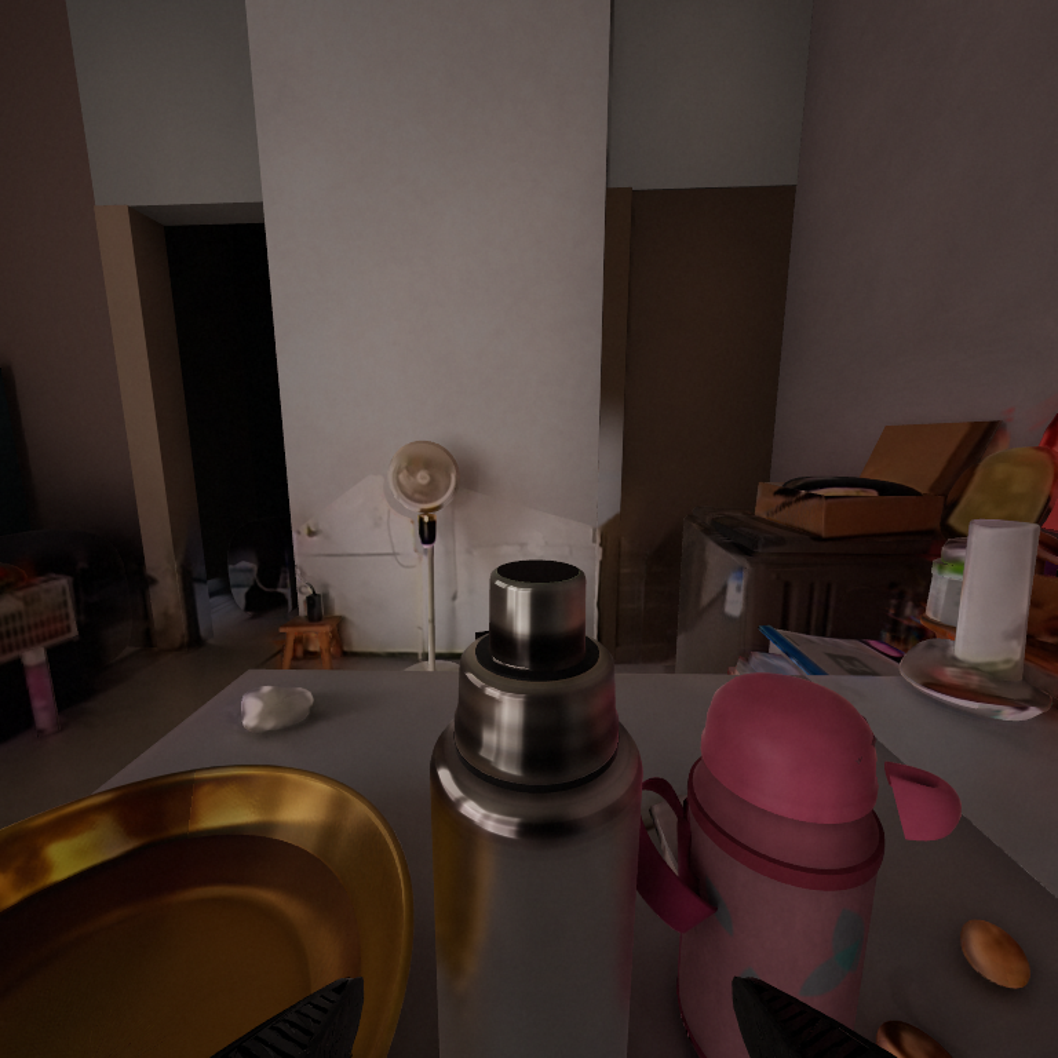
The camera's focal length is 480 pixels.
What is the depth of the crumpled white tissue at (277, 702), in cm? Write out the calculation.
Actual size ≈ 4.9 cm
Edge pixels: (277, 686), (277, 729)
Size in pixels = 729 - 686 = 43 px
Depth = focal length · actual size / size in pixels = 480 · 4.9 / 43 = 54.7 cm
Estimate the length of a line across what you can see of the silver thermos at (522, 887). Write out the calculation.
Actual size ≈ 7.8 cm
Edge pixels: (434, 887), (636, 887)
Size in pixels = 636 - 434 = 202 px
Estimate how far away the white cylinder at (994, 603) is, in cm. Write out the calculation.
Actual size ≈ 19.2 cm
Edge pixels: (986, 672), (1005, 520)
Size in pixels = √((1005 - 986)² + (672 - 520)²) = 153 px
Depth = focal length · actual size / size in pixels = 480 · 19.2 / 153 = 60.2 cm
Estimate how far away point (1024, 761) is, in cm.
50.3
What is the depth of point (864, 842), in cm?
21.7
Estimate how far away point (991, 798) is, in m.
0.451
